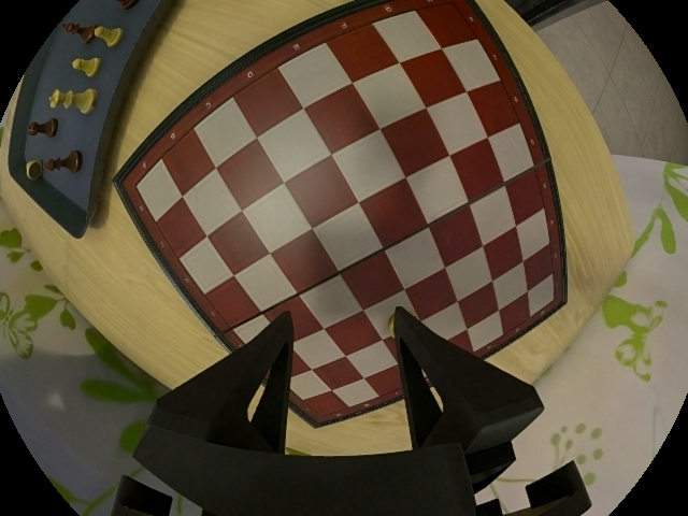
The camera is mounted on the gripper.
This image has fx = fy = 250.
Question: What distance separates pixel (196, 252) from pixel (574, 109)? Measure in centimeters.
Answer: approx. 37.7 centimeters

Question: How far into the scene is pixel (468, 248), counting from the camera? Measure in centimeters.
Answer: approx. 17.4 centimeters

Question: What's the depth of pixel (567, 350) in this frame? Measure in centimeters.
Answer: approx. 26.1 centimeters

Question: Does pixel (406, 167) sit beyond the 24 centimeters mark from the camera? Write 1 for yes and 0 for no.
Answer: 0

